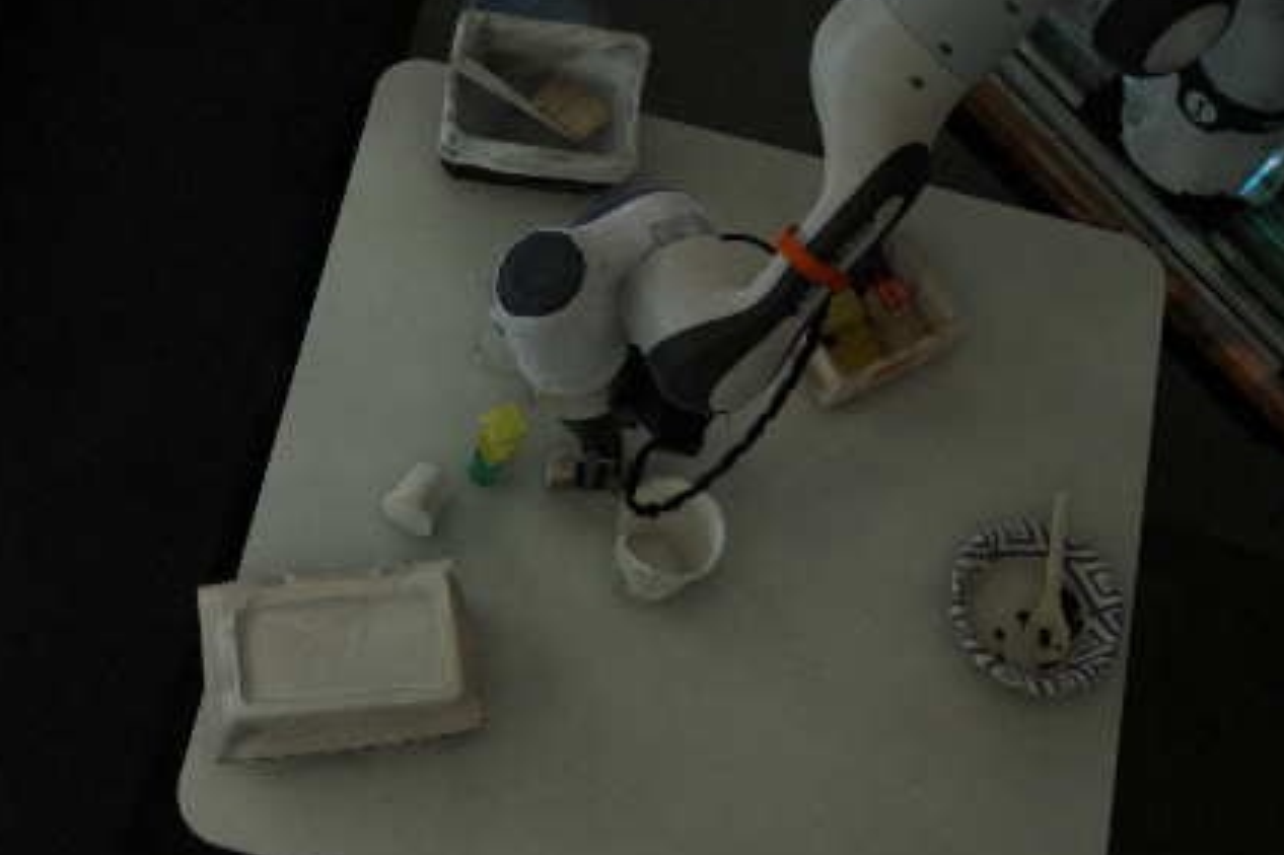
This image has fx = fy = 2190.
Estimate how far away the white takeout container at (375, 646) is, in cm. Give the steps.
Physical size ≈ 22.3 cm
Edges: (203, 674), (474, 640)
Apparent size = √((474 - 203)² + (674 - 640)²) = 273 px
Distance = focal length · physical size / apparent size = 2190 · 22.3 / 273 = 178.9 cm
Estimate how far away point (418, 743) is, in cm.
182.2
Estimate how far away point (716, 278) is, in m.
1.60
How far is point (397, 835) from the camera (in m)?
1.79
